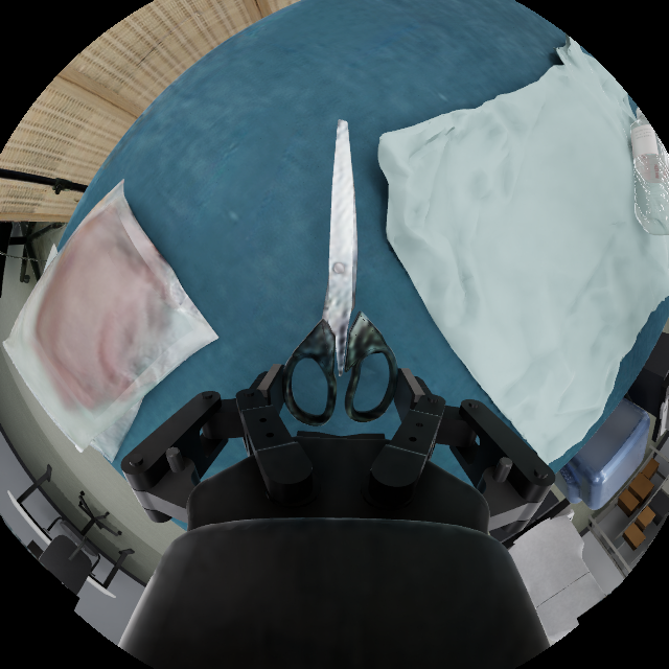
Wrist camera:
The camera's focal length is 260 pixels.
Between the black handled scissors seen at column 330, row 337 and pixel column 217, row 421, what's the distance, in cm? 7.0 cm
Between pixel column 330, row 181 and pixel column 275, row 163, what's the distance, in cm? 4.8 cm
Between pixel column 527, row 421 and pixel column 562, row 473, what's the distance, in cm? 43.3 cm
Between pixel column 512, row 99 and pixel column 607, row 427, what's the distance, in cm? 61.4 cm
